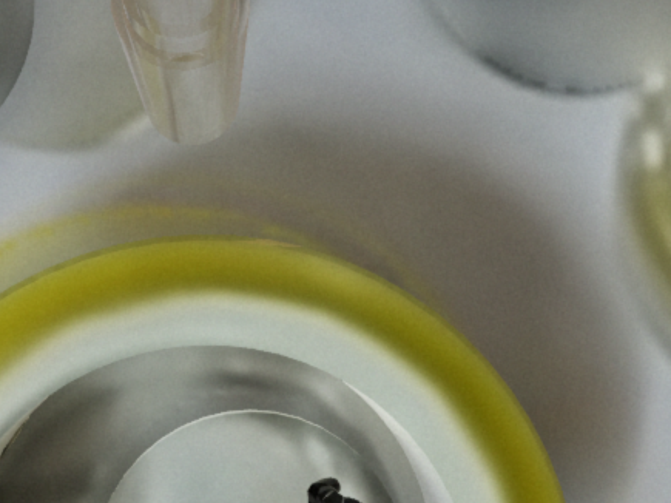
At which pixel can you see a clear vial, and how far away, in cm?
(159, 2), 16.8 cm

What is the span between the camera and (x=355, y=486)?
0.195m

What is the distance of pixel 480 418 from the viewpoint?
180 mm

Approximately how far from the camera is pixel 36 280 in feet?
0.567

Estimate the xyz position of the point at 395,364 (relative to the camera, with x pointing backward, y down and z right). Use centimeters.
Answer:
(-17.9, 1.7, 0.9)

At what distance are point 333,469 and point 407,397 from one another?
0.024m

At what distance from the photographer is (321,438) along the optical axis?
0.198 m

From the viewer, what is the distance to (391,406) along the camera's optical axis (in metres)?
0.179

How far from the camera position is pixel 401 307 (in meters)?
0.179

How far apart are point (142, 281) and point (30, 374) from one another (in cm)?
2.1

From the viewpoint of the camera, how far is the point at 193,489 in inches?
7.40

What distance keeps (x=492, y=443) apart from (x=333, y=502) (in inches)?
3.52

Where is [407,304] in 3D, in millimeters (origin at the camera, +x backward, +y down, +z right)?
(-179, 8, 11)

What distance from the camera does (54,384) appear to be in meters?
0.173

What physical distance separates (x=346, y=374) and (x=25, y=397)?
48mm

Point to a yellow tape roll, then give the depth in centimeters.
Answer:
(104, 315), 17.4 centimeters

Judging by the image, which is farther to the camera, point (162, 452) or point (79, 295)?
point (162, 452)
